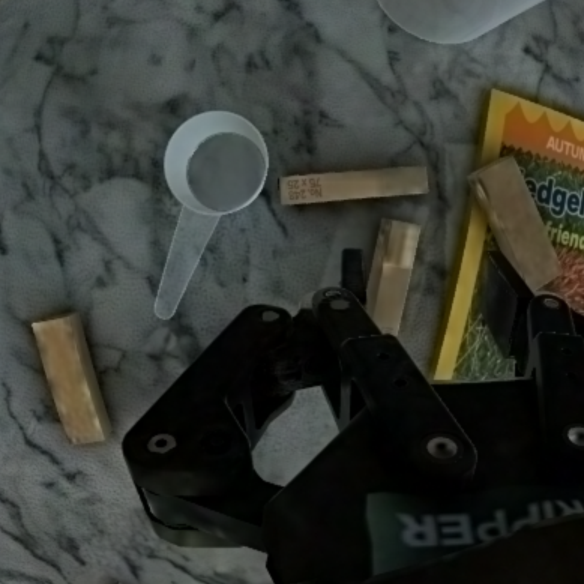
| sensor-to-small translucent measuring cup at (197, 162) distance | 25.0 cm. |
| depth of the wooden block at (316, 192) | 23.2 cm. |
| depth of point (161, 560) | 29.2 cm. |
